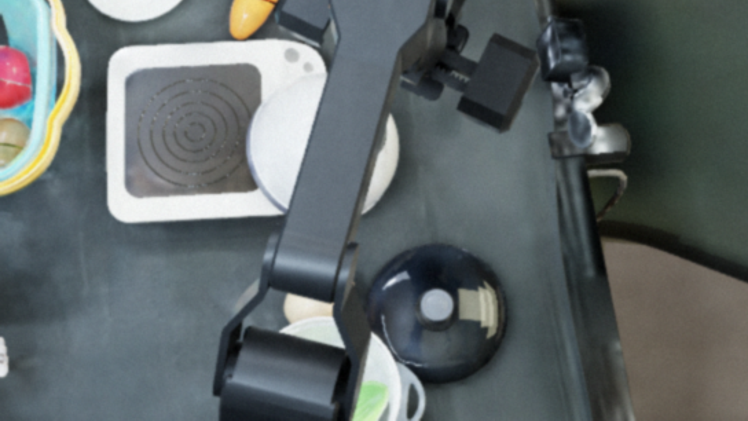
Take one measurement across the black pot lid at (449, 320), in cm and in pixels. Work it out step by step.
Real size ≈ 11.4 cm
Endpoints: (390, 261), (489, 360)
Apparent size = √((489 - 390)² + (360 - 261)²) = 140 px
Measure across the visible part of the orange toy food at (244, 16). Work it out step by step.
Real size ≈ 2.9 cm
Endpoints: (231, 11), (262, 24)
Apparent size = √((262 - 231)² + (24 - 11)²) = 34 px
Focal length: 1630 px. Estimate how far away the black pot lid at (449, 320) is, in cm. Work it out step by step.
Distance from the camera = focal length × real size / apparent size = 1630 × 11.4 / 140 = 132.7 cm
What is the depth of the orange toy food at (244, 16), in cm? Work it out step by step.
Distance from the camera = focal length × real size / apparent size = 1630 × 2.9 / 34 = 139.0 cm
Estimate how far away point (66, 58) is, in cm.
126.6
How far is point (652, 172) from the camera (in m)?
1.614
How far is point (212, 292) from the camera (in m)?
1.333
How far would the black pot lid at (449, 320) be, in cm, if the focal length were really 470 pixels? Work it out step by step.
Distance from the camera = focal length × real size / apparent size = 470 × 11.4 / 140 = 38.3 cm
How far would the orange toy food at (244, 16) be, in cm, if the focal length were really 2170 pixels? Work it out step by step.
Distance from the camera = focal length × real size / apparent size = 2170 × 2.9 / 34 = 185.1 cm
